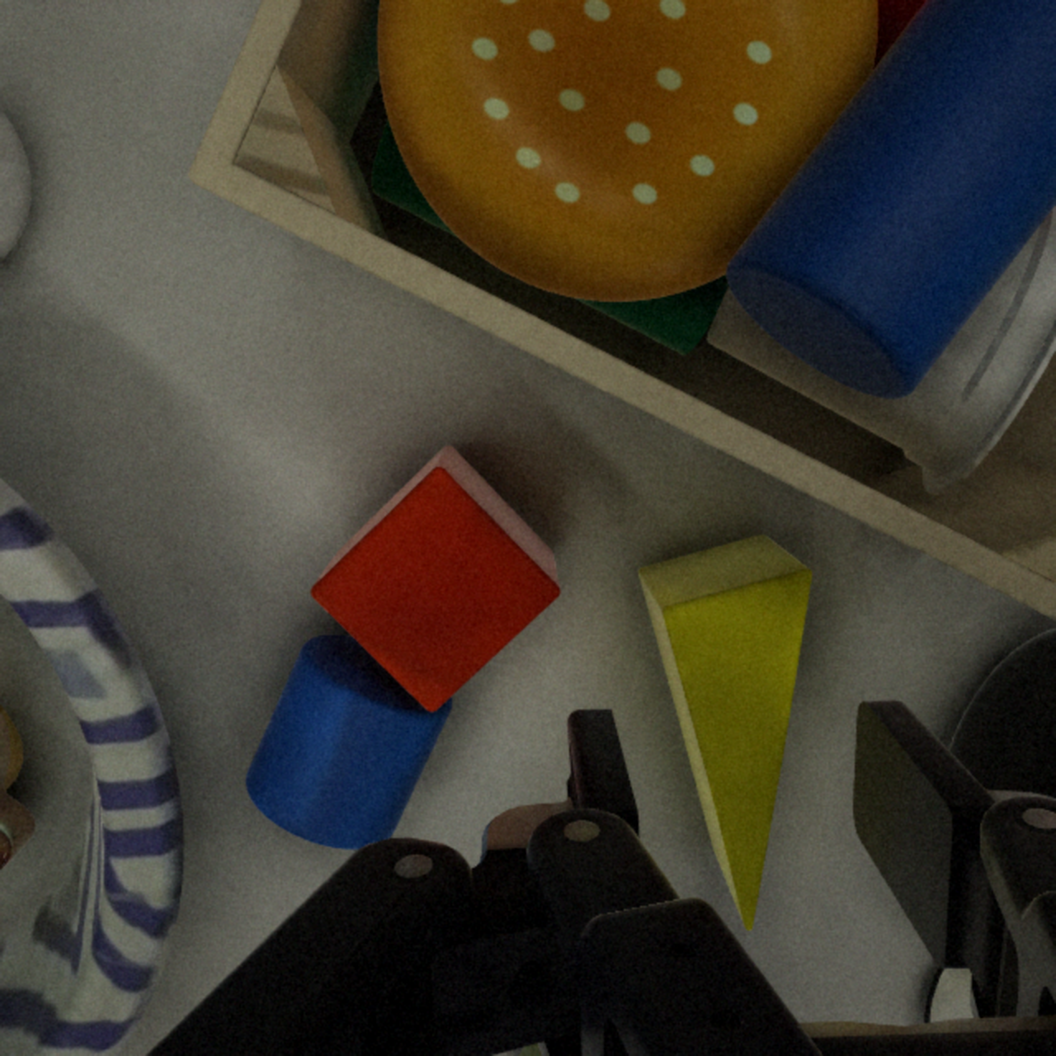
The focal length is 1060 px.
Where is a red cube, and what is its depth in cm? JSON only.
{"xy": [411, 593], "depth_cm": 17.0}
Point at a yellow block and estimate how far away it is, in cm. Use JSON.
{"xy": [733, 659], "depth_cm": 17.3}
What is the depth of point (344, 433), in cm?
19.6
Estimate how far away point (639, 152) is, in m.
0.137
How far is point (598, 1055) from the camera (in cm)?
9.4
